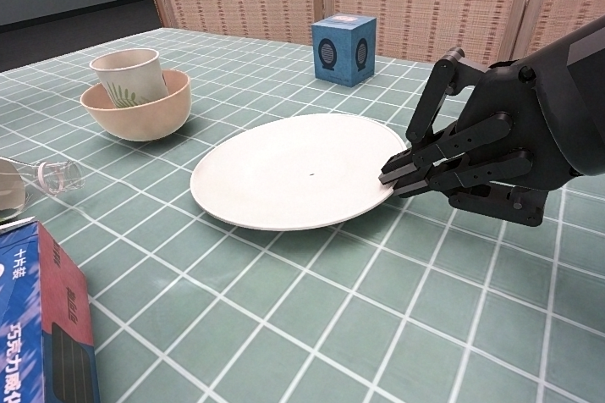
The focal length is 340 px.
Depth comparison of the blue box seen at (337, 64) and the white plate seen at (272, 173): the farther is the blue box.
Width-wise, the blue box seen at (337, 64) comes in at 9cm.
The beige bowl seen at (153, 123) lies at roughly 36cm from the camera.
